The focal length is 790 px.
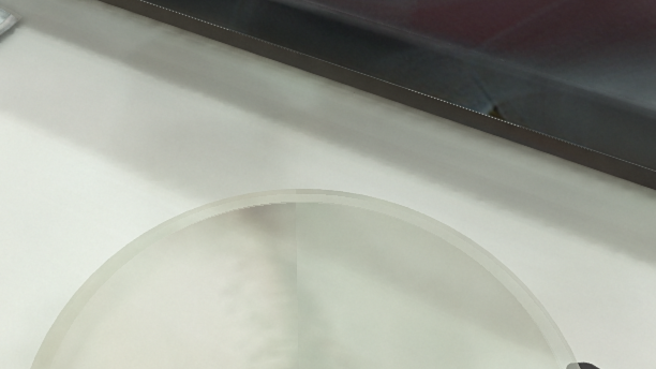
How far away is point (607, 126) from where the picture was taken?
8.57 inches

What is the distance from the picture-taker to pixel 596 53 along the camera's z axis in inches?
8.84

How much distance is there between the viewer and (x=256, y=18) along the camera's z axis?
25.1 cm

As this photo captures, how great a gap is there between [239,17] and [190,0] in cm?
2.0

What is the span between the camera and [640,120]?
21.2 centimetres

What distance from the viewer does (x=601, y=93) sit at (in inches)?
8.41

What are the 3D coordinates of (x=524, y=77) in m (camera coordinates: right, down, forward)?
(0.053, -0.029, 0.220)

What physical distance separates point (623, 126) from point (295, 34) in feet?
0.325

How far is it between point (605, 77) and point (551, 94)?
0.014 metres

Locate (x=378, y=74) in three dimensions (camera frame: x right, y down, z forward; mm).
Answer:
(15, -34, 243)

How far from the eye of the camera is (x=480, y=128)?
37.7cm

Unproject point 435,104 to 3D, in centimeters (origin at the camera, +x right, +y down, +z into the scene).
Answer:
(5.1, -3.8, 38.0)

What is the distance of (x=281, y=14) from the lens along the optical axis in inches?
9.65

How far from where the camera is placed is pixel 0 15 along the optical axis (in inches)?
12.55

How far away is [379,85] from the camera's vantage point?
0.389 metres
